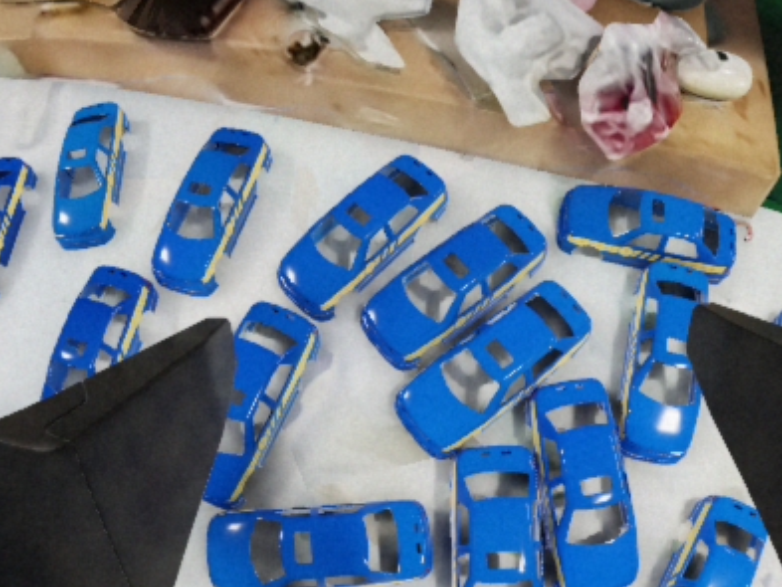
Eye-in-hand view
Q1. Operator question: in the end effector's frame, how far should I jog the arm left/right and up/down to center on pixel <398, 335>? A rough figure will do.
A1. You'd move 1 cm to the left and 13 cm down.

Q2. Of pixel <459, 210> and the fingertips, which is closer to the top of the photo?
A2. Pixel <459, 210> is nearer the top of the photo than the fingertips.

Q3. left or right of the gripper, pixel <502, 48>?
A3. I'd say right.

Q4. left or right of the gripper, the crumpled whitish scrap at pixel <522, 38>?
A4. I'd say right.

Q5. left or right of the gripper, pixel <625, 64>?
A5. I'd say right.

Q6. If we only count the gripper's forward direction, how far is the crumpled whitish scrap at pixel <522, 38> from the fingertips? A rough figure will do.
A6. 32 cm in the pointing direction.

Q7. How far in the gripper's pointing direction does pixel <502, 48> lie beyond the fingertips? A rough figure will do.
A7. Approx. 32 cm.

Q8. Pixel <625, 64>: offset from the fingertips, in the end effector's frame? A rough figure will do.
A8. The hand-frame displacement from the fingertips to pixel <625, 64> is 14 cm to the right, 4 cm up and 29 cm forward.

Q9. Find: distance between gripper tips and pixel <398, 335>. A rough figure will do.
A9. 27 cm in a straight line.

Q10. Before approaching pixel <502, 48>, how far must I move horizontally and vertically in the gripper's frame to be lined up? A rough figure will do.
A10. To center pixel <502, 48> on the tool axis, the gripper moves 6 cm to the right and 4 cm up.

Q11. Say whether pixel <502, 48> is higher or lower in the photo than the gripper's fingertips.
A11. Pixel <502, 48> is higher in the photo.

